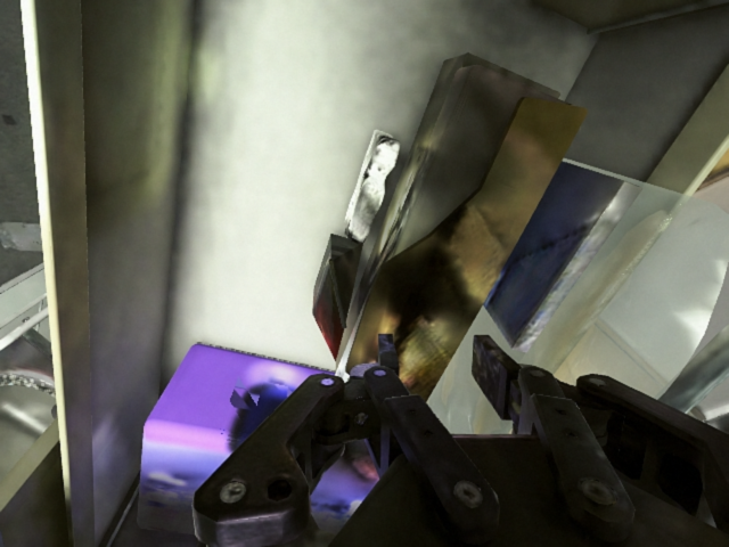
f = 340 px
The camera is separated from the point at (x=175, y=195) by 33.9 centimeters.
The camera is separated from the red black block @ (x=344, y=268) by 29.8 centimeters.
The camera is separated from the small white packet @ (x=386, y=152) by 28.0 centimeters.
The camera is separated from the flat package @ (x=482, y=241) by 25.6 centimeters.
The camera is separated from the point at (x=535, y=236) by 25.2 centimeters.
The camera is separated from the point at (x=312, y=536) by 7.1 centimeters.
